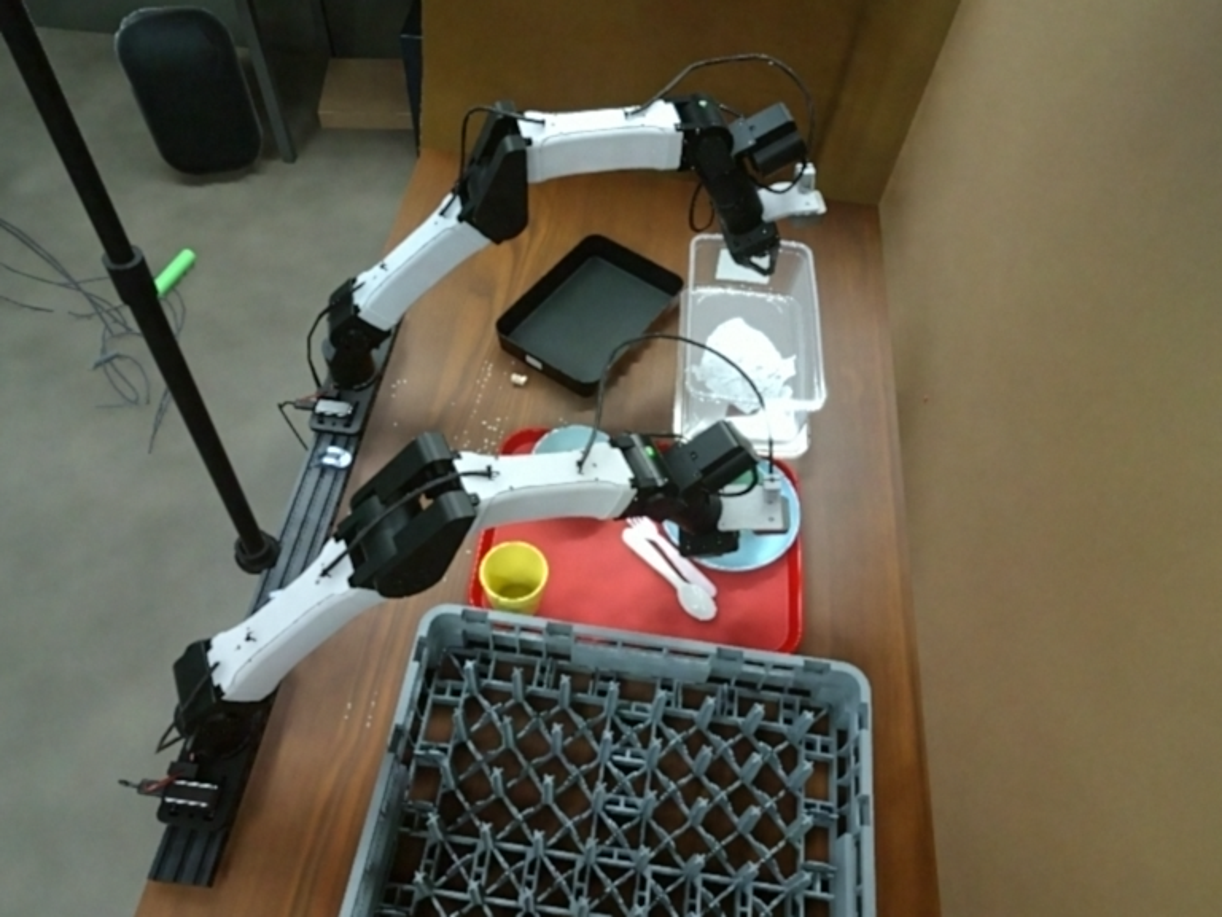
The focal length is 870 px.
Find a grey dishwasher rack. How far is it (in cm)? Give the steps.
Location: (858, 885)
Endpoints: (381, 760), (871, 760)
Apparent span = 871 - 381 = 490 px
Real span: about 51.6 cm
Distance = focal length * real span / apparent span = 870 * 51.6 / 490 = 91.6 cm
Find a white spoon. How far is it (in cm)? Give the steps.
Location: (691, 599)
Endpoints: (625, 530), (712, 617)
Apparent span = sqrt((712 - 625)^2 + (617 - 530)^2) = 123 px
Real span: about 16.0 cm
Distance = focal length * real span / apparent span = 870 * 16.0 / 123 = 113.2 cm
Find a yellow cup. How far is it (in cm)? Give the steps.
Location: (513, 572)
Endpoints: (480, 572), (543, 582)
Apparent span = sqrt((543 - 480)^2 + (582 - 572)^2) = 64 px
Real span: about 7.9 cm
Distance = focal length * real span / apparent span = 870 * 7.9 / 64 = 107.4 cm
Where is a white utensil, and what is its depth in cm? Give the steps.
Location: (680, 562)
Endpoints: (639, 523), (713, 596)
Apparent span = sqrt((713 - 639)^2 + (596 - 523)^2) = 104 px
Real span: about 13.7 cm
Distance = focal length * real span / apparent span = 870 * 13.7 / 104 = 114.6 cm
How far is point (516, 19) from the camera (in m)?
1.347
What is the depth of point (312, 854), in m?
0.903
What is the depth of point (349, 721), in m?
0.981
